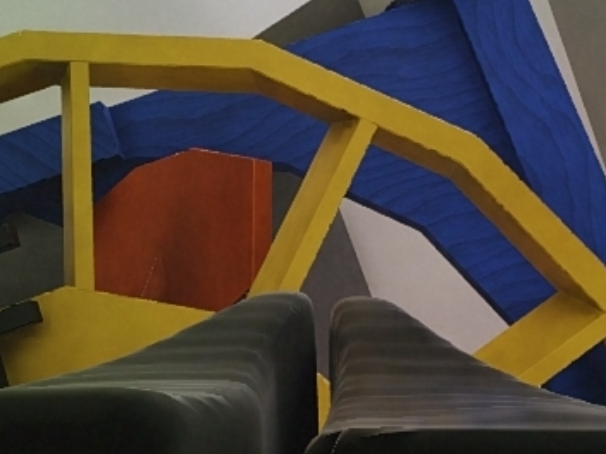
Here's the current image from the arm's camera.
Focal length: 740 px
Input: distance from camera to the spot at pixel 401,121 (mm)? Leave out the unit.
Output: 133
Input: Check whether the spot at pixel 173,31 lies at a greater depth than the spot at pixel 52,234. Return a boolean.
Output: True
Input: Tell me the distance between the camera and the spot at pixel 245,49. Answer in mm. Leave out the unit.
Output: 137
Input: Which lies at a shorter distance from the camera: the spot at pixel 171,131 or the spot at pixel 104,327?
Output: spot at pixel 104,327
Input: In this picture, how far from the camera is the spot at pixel 482,231 (mm)? Leave out the unit.
Output: 195
